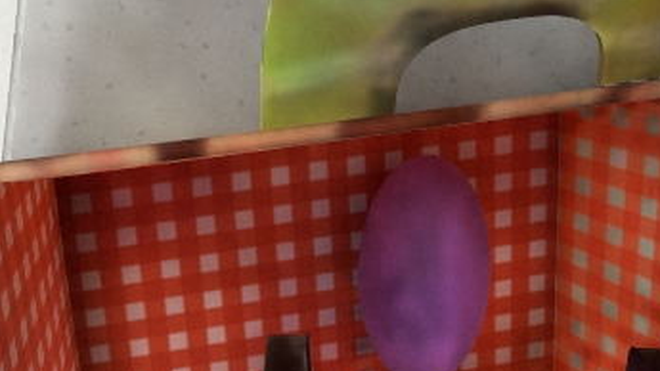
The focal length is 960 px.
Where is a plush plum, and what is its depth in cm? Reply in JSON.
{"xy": [442, 289], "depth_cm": 22.0}
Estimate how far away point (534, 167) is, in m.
0.272
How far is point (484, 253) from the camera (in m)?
0.226
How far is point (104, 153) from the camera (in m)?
0.147
